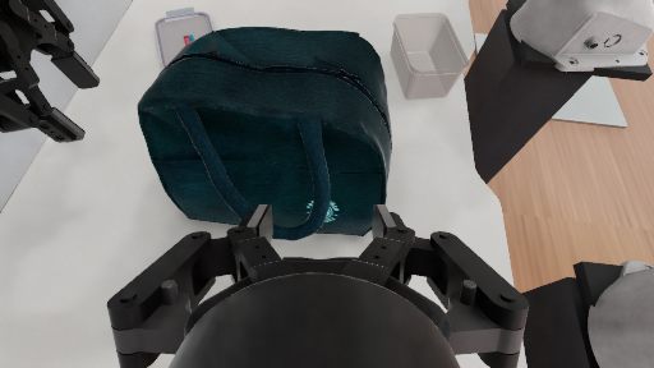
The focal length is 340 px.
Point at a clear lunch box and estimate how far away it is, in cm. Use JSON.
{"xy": [418, 63], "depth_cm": 54.4}
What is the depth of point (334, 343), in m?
0.057
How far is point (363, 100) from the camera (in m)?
0.292
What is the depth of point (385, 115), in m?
0.326
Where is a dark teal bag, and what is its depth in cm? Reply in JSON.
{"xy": [256, 150], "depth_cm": 28.9}
